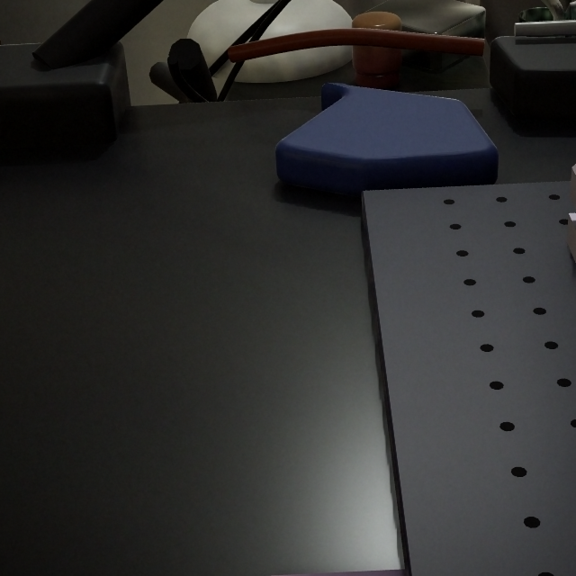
Query: What's the distance to the blue case seen at x=372, y=130 from the camera position? In centimetres, please.
Result: 63.9
Query: Estimate the real-world distance between the spot at x=458, y=32 and the blue case seen at x=372, y=130. In centimetres, please.
Result: 95.2
Query: Relative to the camera, is the spot at x=23, y=271 nearer than the spot at x=458, y=32? True or false?
Result: true
Query: What's nearer the camera in this picture, the spot at x=193, y=212 or the spot at x=547, y=455?
Result: spot at x=547, y=455
